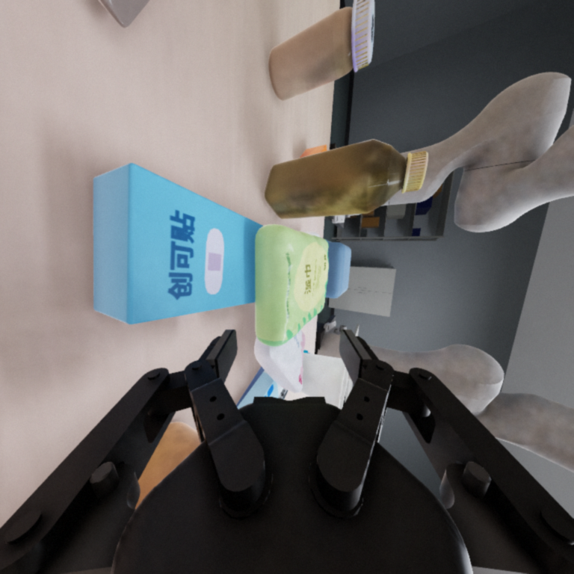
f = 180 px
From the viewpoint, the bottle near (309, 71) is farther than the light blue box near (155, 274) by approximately 10.7 centimetres.
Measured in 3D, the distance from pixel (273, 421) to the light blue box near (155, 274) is 8.7 centimetres.
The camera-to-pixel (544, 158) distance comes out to 26.7 centimetres.
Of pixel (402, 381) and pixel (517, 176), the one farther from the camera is pixel (517, 176).
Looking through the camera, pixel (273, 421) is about 6.7 centimetres away.
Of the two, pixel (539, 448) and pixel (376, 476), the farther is pixel (539, 448).
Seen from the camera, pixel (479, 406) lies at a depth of 37.6 centimetres.
